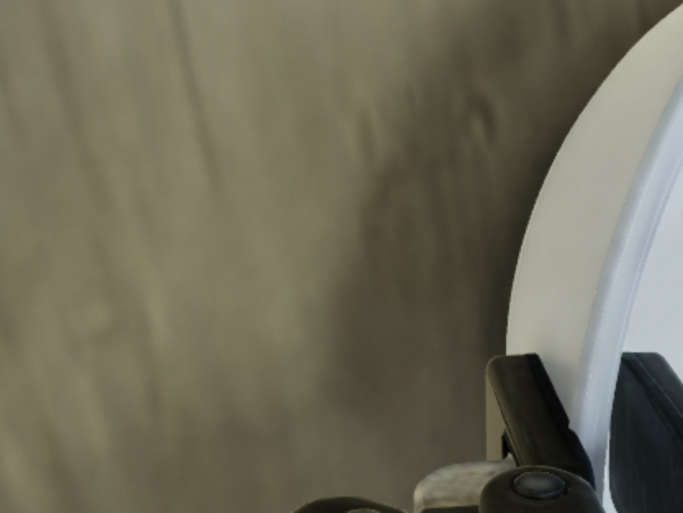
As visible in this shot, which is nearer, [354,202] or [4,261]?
[4,261]

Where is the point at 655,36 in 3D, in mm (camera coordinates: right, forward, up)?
(44, 172, 31)

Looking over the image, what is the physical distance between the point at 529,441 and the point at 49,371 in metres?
0.059

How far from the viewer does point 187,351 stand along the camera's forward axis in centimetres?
16.4

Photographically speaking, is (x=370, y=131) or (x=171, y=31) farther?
(x=370, y=131)

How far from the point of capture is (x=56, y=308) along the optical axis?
0.152 meters

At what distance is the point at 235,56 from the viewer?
158 millimetres

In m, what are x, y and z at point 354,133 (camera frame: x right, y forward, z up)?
(0.002, 0.171, 0.017)

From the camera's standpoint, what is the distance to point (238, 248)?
165 mm

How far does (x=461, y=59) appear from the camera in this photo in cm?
17.9

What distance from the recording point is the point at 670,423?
141 millimetres

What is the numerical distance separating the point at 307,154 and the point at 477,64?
0.031 meters

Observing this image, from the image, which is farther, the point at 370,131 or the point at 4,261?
the point at 370,131

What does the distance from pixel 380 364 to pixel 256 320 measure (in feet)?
0.077

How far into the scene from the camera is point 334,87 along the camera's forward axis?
6.61 inches

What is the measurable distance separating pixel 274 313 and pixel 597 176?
0.048m

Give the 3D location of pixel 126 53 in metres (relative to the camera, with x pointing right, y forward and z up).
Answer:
(-0.026, 0.150, 0.025)

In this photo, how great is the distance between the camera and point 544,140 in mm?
192

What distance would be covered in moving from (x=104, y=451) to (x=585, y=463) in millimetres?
63

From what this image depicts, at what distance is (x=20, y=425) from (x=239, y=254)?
0.035m

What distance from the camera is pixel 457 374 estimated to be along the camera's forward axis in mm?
193
